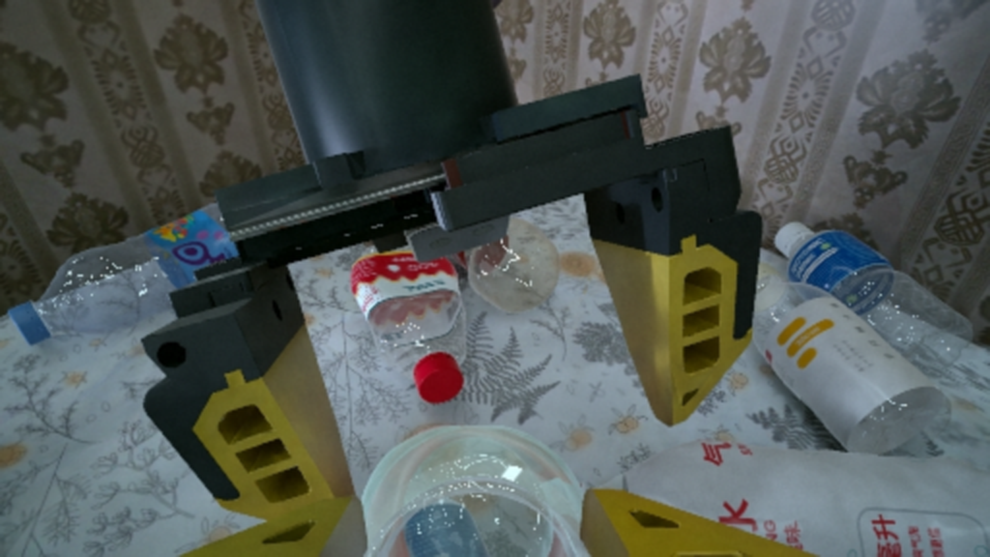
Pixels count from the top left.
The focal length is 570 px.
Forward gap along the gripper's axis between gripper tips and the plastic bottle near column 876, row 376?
21 cm.
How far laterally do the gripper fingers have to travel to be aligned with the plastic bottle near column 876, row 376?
Right 23 cm.
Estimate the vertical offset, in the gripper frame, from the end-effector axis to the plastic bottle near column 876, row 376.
Down 12 cm.
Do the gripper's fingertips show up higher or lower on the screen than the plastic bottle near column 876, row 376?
Lower.
